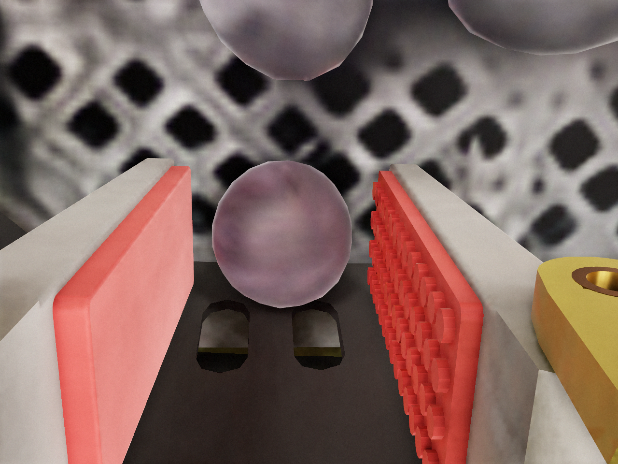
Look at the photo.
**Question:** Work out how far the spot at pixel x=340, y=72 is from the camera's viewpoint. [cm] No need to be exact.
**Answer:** 11 centimeters

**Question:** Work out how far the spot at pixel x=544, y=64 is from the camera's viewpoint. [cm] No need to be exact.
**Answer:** 11 centimeters

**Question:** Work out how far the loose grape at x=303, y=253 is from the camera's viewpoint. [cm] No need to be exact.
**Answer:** 10 centimeters

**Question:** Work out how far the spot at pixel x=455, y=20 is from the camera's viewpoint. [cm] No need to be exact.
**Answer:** 11 centimeters

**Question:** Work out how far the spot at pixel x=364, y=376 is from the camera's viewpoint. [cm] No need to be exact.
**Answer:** 10 centimeters

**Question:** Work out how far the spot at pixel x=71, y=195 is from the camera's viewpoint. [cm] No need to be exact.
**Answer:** 12 centimeters

